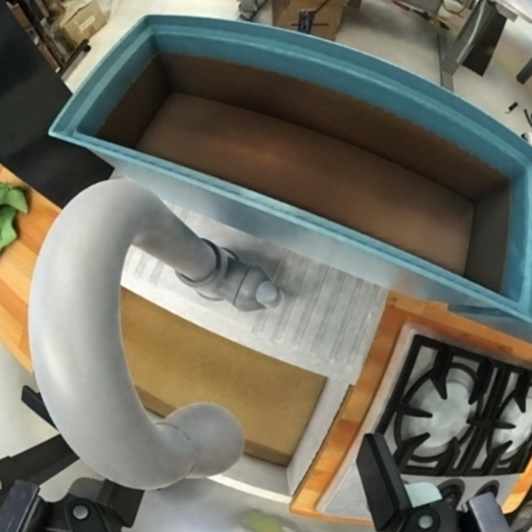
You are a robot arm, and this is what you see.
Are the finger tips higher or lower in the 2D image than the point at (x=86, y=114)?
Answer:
lower
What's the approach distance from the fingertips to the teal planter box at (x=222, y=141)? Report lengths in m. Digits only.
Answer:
0.098
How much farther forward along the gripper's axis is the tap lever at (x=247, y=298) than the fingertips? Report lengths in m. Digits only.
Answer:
0.098
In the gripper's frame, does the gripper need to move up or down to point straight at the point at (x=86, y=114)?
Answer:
up
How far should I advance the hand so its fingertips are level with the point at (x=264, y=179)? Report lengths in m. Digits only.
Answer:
0.086
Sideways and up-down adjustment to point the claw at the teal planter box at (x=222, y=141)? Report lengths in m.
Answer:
left by 0.022; up by 0.130
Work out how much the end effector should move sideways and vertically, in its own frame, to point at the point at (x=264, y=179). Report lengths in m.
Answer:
right by 0.004; up by 0.104
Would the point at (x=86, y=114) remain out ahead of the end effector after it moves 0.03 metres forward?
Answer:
yep
